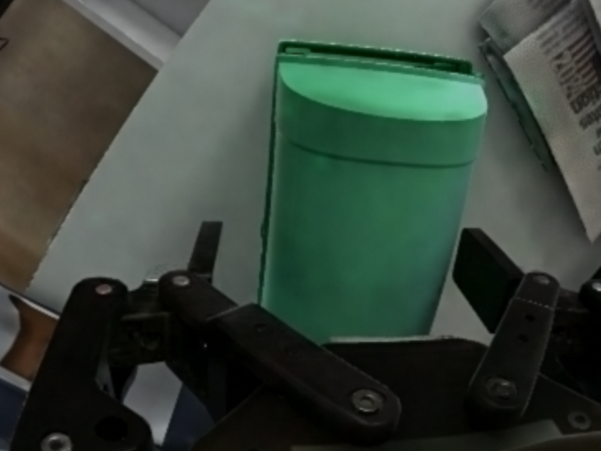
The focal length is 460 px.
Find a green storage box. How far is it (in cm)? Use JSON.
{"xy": [354, 134], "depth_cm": 12.8}
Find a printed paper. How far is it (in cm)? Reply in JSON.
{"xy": [525, 4], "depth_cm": 19.3}
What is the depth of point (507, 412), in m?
0.062
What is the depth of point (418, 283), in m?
0.145
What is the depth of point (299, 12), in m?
0.206
